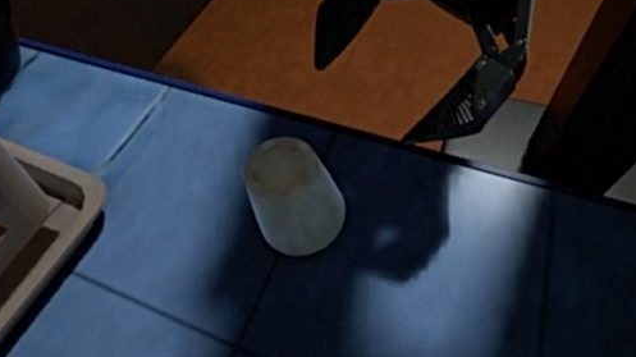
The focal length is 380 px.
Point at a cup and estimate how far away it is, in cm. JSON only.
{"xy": [287, 172], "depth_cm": 26.3}
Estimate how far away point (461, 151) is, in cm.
101.5
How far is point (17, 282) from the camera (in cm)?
31.3
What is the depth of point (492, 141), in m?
1.025
